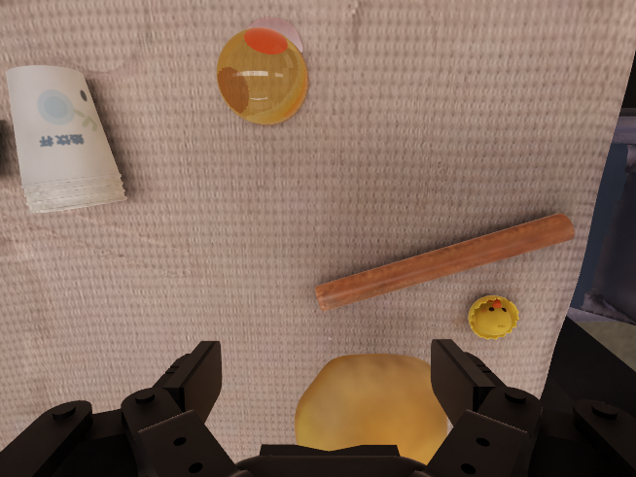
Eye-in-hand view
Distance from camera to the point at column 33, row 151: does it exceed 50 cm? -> No
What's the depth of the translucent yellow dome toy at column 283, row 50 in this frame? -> About 23.3 cm from the camera.
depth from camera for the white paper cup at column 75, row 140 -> Somewhere near 25.2 cm.
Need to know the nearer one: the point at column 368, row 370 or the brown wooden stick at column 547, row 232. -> The point at column 368, row 370 is nearer.
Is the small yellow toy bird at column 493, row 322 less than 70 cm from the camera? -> Yes
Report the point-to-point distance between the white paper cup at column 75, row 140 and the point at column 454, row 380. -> About 29.4 cm, straight-line.
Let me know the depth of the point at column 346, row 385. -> The camera is 22.4 cm from the point at column 346, row 385.
